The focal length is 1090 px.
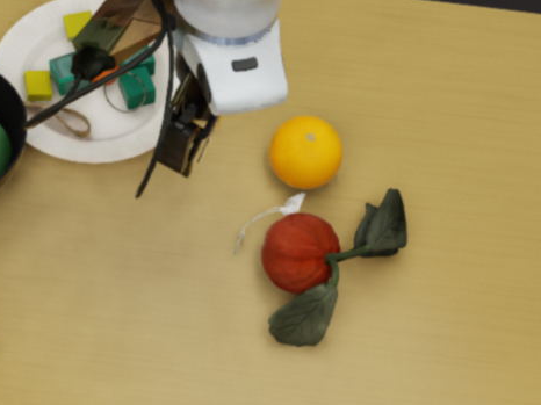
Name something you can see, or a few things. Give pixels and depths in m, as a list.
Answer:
- orange (318, 153): 1.132 m
- red toy vegetable (288, 247): 1.061 m

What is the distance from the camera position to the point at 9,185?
1139 mm

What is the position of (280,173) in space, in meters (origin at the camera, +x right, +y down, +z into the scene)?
(0.010, -0.030, 1.148)

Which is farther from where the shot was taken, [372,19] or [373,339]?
[372,19]

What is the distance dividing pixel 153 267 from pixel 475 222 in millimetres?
344

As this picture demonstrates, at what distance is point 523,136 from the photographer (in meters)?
1.240

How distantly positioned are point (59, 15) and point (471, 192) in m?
0.496

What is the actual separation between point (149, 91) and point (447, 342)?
409mm

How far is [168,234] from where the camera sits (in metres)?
1.132

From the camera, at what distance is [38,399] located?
1.031 m

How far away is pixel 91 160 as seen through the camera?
113.9cm

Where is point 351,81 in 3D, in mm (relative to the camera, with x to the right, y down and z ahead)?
(89, -135, 1251)

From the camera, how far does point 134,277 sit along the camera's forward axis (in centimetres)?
110.4

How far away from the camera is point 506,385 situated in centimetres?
109.5

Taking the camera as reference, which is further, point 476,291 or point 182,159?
point 476,291

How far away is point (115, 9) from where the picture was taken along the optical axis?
933 millimetres

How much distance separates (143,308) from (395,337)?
0.833ft
